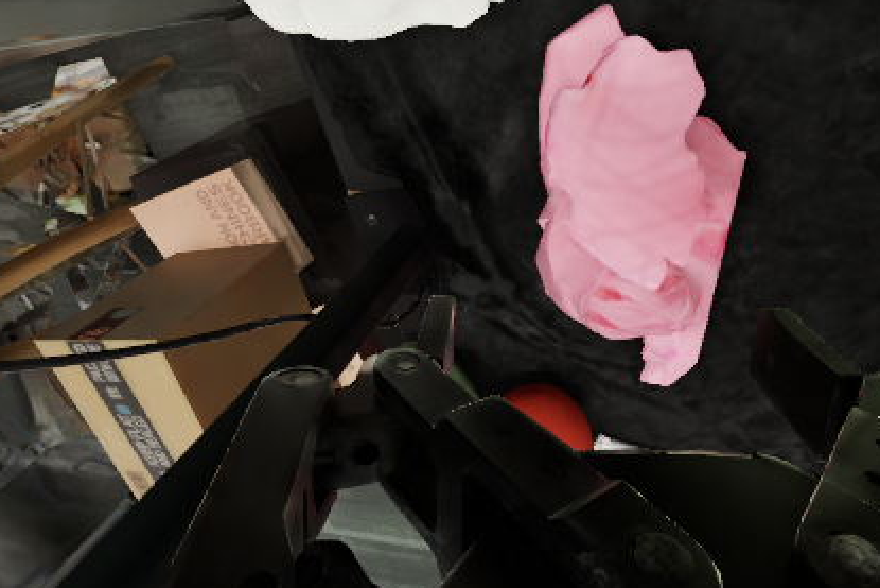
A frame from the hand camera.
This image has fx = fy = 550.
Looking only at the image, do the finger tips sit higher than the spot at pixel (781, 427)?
Yes.
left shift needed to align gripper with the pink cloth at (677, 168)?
No.
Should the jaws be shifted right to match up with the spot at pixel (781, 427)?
Yes.
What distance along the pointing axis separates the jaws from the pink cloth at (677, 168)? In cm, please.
15.3
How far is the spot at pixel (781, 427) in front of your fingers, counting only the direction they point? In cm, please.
17.4
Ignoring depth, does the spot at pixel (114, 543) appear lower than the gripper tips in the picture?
Yes.
